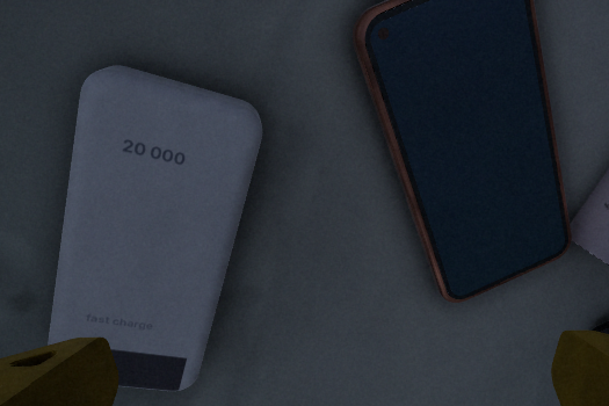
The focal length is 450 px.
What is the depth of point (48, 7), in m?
0.171
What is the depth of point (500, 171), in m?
0.224
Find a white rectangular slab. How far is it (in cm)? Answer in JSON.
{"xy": [128, 147], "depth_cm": 17.0}
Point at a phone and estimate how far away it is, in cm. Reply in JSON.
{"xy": [484, 133], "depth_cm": 21.5}
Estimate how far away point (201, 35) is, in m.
0.185
